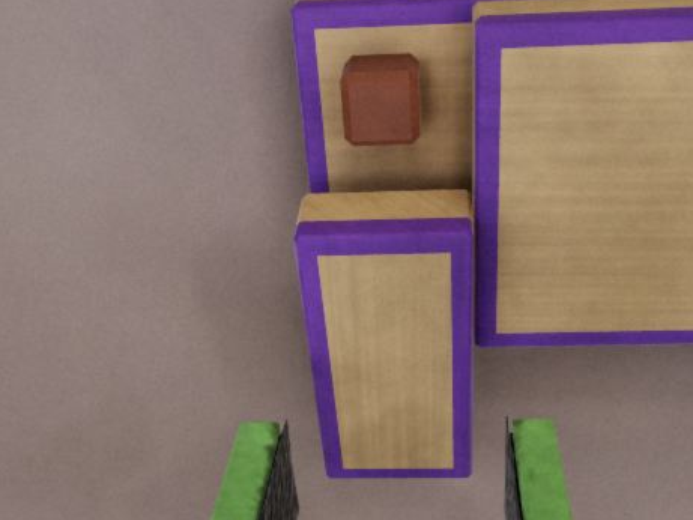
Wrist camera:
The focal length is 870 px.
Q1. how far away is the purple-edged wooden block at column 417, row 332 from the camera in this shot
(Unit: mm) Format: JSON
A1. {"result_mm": 161}

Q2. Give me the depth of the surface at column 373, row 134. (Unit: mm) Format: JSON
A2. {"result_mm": 153}

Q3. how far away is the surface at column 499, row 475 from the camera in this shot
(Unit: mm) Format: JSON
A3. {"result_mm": 227}

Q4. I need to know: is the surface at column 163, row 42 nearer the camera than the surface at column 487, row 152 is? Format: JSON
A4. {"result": false}

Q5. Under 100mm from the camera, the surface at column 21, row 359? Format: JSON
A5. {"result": false}

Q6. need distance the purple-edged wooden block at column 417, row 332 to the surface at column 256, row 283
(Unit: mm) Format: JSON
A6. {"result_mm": 55}

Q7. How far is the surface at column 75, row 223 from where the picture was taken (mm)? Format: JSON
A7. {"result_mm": 199}

